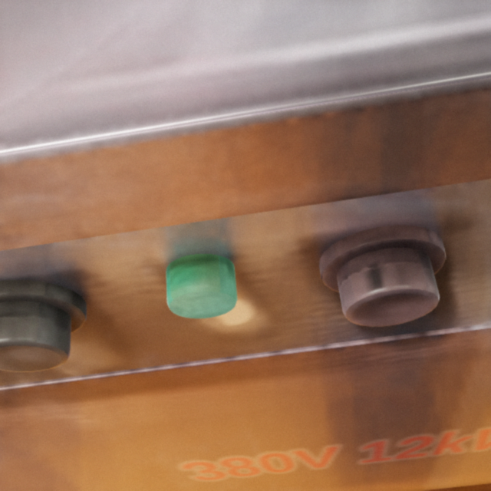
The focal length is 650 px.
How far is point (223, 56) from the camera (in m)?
0.14
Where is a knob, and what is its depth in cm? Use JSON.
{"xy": [387, 283], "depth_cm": 18.9}
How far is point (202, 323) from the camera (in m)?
0.25
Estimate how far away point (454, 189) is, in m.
0.18
